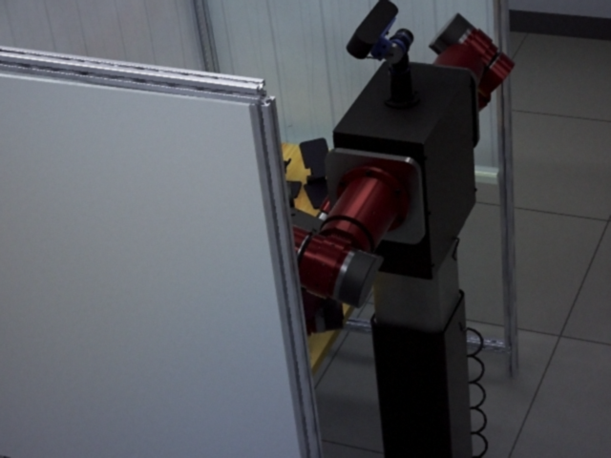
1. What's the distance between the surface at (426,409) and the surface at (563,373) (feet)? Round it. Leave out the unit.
3
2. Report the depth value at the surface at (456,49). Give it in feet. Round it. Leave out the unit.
10
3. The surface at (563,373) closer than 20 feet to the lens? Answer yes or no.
Yes
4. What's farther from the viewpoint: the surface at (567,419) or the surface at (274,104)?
surface at (567,419)
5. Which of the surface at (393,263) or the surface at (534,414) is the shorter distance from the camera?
surface at (393,263)
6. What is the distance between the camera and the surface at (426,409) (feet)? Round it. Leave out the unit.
10
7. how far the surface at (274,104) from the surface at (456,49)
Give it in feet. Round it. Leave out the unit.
3
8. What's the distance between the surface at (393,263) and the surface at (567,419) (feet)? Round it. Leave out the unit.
4
